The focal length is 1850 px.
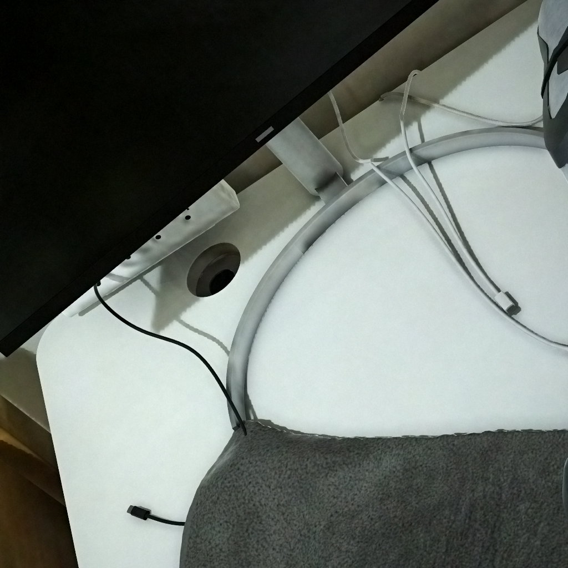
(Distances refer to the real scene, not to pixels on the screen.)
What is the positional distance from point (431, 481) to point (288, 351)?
0.247 meters

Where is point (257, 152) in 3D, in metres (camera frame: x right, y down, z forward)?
(-0.028, -0.136, 1.910)

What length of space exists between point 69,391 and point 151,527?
224mm

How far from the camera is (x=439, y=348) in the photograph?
164.5 centimetres

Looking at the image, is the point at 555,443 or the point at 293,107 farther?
the point at 293,107

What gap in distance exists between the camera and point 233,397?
5.659 feet

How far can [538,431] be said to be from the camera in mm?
1517

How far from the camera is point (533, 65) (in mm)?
1772

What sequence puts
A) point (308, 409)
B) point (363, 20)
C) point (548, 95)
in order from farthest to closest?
point (308, 409) > point (363, 20) > point (548, 95)

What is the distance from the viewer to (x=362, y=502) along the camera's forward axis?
1.587m

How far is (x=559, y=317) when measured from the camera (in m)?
1.589

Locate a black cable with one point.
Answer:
(209,366)

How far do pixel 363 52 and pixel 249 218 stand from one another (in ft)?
1.059

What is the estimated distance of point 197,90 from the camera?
1.565m

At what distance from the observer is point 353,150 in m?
1.847

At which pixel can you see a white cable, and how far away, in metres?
(500, 297), 1.628 metres

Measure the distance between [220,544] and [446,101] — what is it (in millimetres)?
496

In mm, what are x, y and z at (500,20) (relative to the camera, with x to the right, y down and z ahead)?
(215, -261, 1831)

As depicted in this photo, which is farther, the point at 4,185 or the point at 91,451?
the point at 91,451
